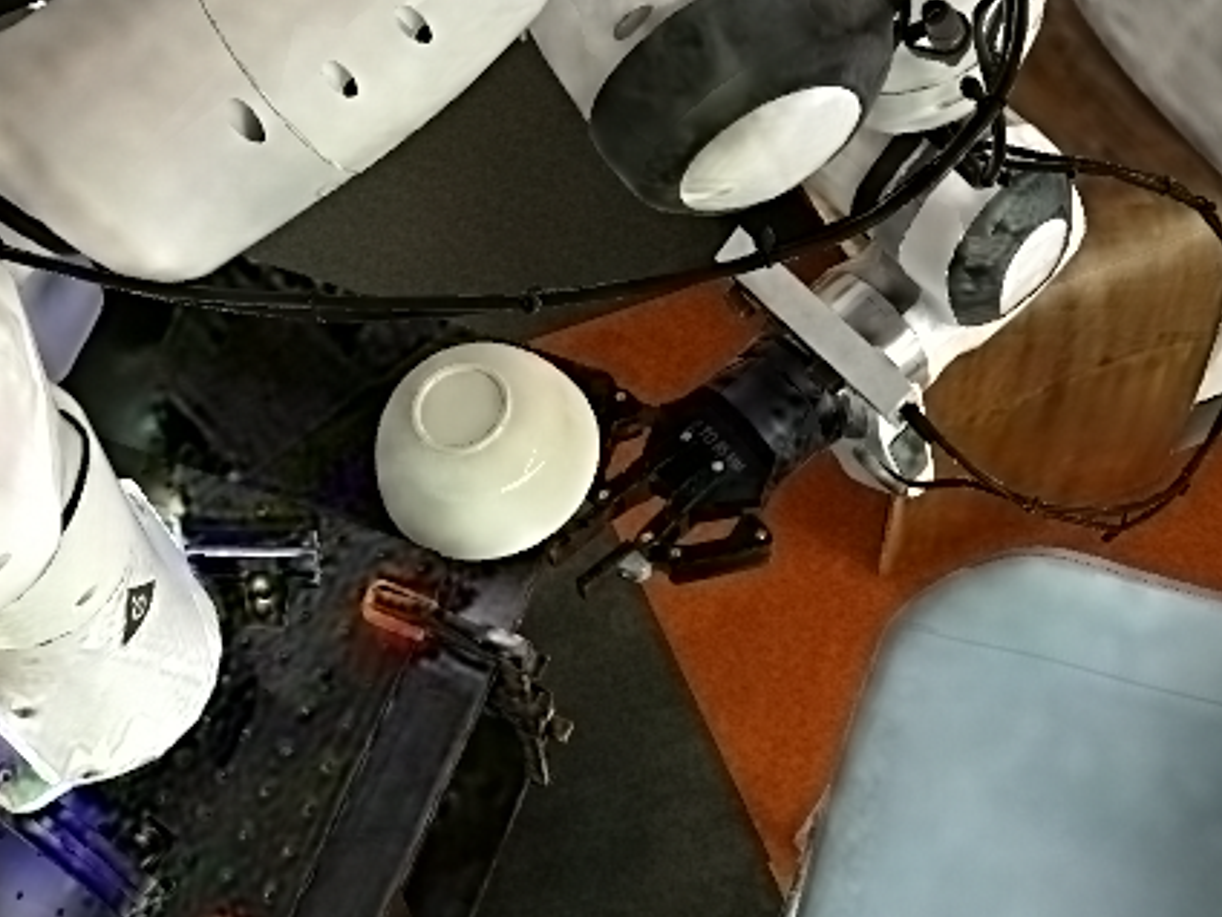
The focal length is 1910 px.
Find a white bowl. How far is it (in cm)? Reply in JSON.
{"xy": [494, 483], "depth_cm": 103.9}
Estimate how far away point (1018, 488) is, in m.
1.820
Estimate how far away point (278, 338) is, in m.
1.170
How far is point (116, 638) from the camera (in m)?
0.922
